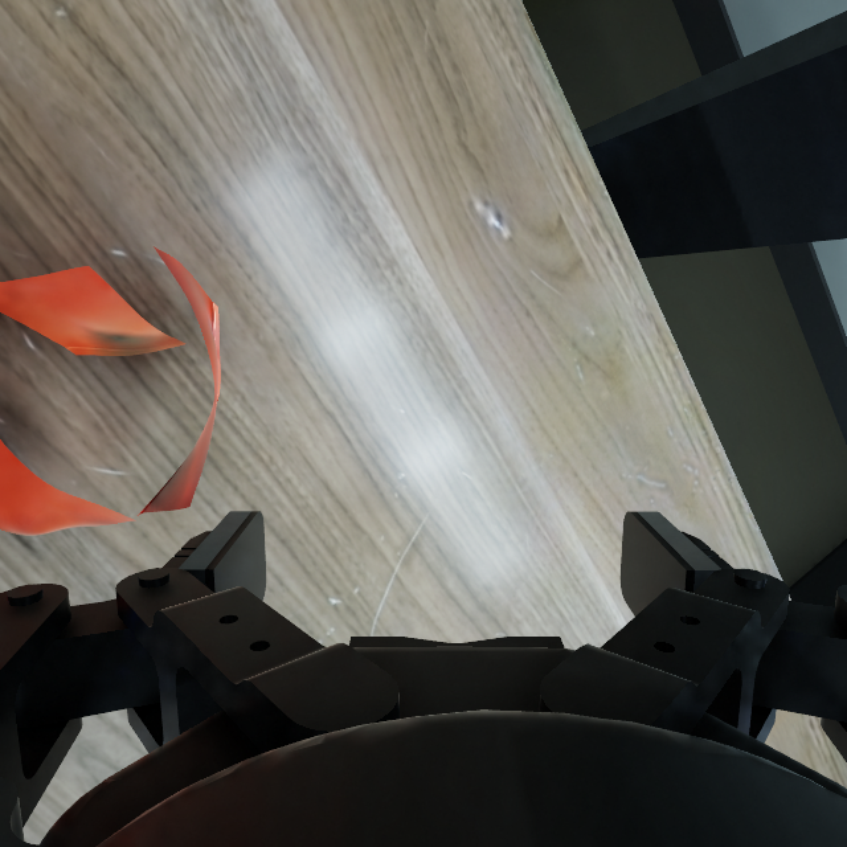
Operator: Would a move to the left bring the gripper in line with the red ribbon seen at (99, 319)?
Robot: Yes
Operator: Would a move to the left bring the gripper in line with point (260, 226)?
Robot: Yes
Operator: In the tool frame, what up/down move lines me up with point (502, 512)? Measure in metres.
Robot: 0.058 down
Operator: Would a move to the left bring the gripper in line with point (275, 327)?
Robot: Yes
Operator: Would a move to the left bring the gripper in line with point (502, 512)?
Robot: No
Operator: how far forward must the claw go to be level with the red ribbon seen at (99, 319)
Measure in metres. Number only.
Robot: 0.075
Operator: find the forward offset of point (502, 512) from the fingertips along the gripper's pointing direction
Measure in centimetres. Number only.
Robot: 19.4
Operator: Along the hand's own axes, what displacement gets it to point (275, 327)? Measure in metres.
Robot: 0.074 left; 0.045 up; 0.158 forward
